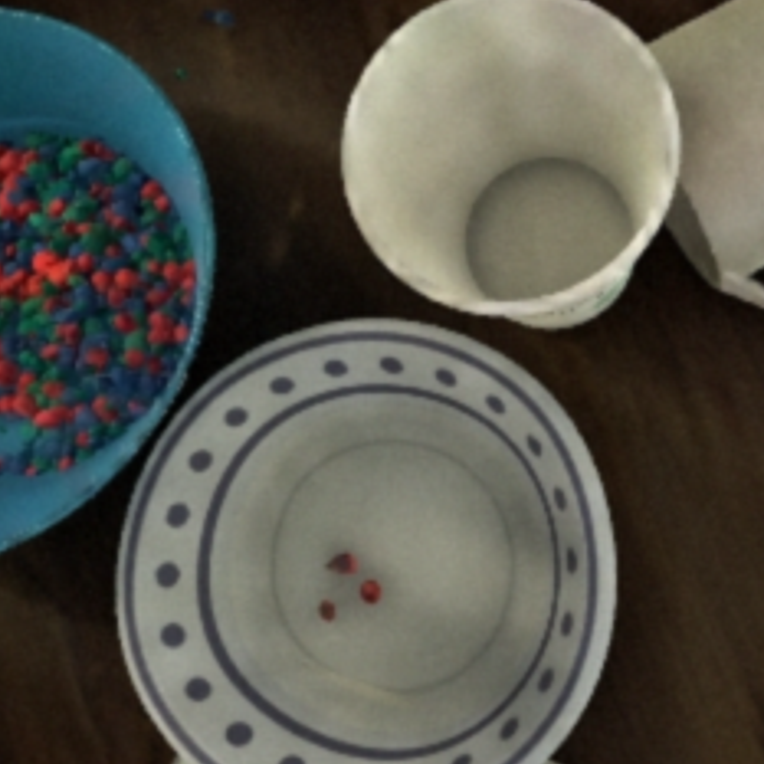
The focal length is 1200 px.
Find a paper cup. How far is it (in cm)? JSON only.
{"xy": [506, 168], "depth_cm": 41.9}
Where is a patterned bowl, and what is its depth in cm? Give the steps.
Location: (509, 644)
Edges: (118, 580), (616, 580)
Size in the image = 616 - 118 = 498 px
Actual size ~ 15.0 cm
Depth = focal length * actual size / size in the image = 1200 * 15.0 / 498 = 36.1 cm
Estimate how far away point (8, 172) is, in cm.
42.8
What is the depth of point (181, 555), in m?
0.375
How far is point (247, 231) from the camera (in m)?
0.430
